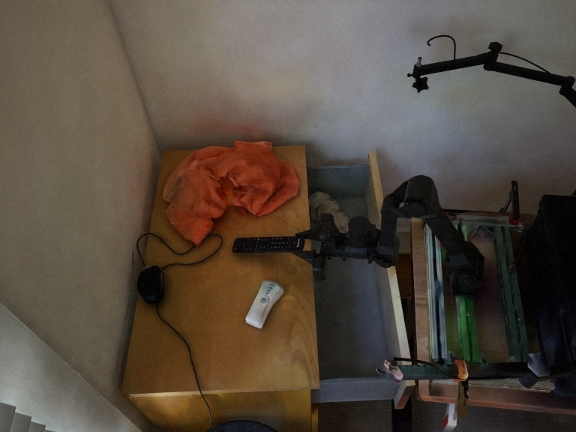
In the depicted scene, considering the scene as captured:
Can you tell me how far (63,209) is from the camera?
39.30 inches

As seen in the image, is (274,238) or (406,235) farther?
(406,235)

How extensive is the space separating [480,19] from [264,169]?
742 millimetres

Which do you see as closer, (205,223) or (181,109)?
(205,223)

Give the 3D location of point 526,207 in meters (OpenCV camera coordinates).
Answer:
(1.000, -0.036, 2.059)

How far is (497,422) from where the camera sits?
1827 millimetres

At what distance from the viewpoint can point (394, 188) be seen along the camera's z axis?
1.950 meters

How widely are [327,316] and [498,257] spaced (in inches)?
20.91

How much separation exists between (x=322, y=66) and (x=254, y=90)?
0.227 m

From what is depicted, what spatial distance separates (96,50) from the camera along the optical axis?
3.984ft

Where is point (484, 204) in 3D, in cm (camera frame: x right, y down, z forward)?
(81.7, -4.8, 203.9)

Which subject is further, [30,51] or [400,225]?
[400,225]

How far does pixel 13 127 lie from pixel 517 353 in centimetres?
117.9

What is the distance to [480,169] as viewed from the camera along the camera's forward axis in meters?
1.864

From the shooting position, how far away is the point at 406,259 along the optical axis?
2.267 meters

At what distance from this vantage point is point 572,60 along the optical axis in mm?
1476

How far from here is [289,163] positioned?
161.4 centimetres
